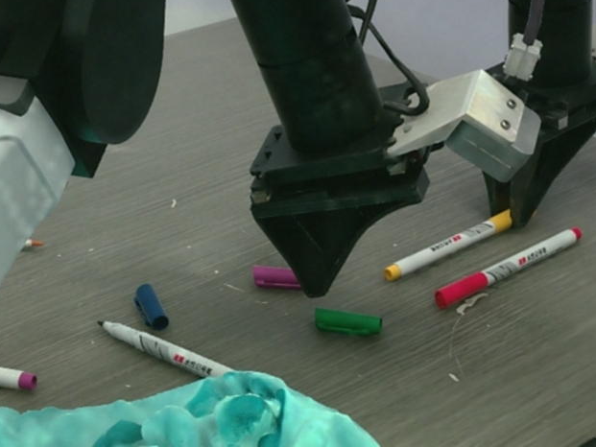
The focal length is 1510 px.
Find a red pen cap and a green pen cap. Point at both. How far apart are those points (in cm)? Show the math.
Red pen cap: at (476, 280), depth ≈ 95.7 cm
Green pen cap: at (334, 322), depth ≈ 91.0 cm
Gap across the image ≈ 9.2 cm
Depth gap = 95.7 - 91.0 = 4.7 cm
Total distance = √(gap across the image² + depth gap²) = √(9.2² + 4.7²) = 10.3 cm
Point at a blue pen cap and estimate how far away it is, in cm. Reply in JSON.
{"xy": [161, 321], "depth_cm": 91.8}
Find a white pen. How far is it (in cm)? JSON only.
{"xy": [548, 249], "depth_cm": 100.5}
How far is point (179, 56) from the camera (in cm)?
137.3
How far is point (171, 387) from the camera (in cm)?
85.5
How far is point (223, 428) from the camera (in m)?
0.713
